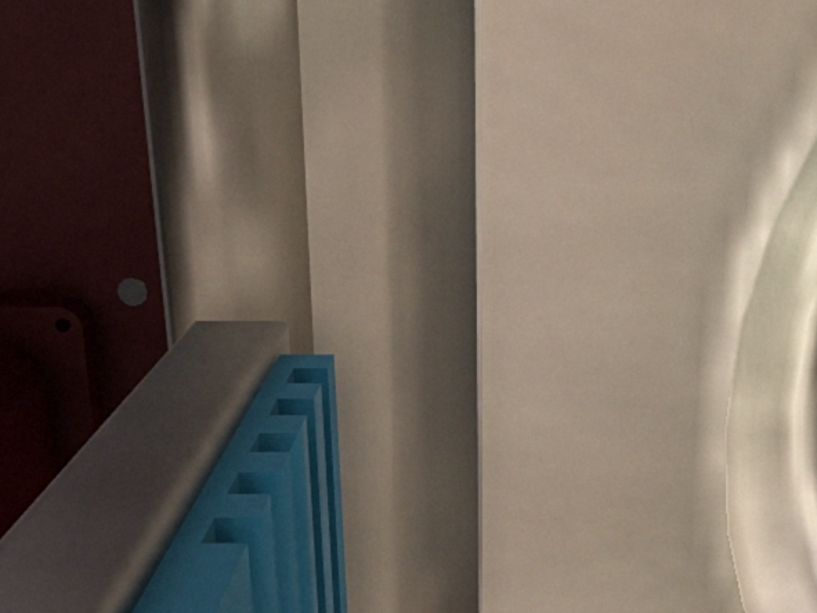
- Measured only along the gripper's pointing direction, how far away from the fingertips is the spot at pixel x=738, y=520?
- 0.005 m.
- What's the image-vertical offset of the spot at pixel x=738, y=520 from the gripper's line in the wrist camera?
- 0.005 m down.
